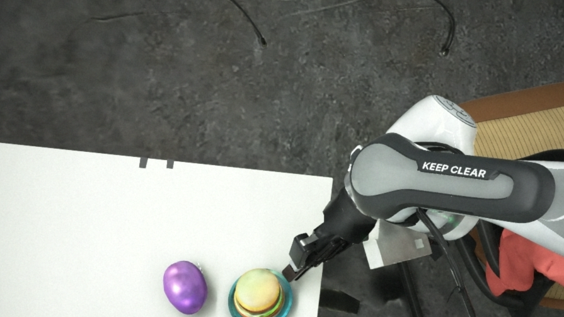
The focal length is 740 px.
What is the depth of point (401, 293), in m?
1.94
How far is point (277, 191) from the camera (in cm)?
119.9
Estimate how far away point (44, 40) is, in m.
2.30
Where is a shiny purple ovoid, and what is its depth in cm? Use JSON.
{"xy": [178, 283], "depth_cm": 106.5}
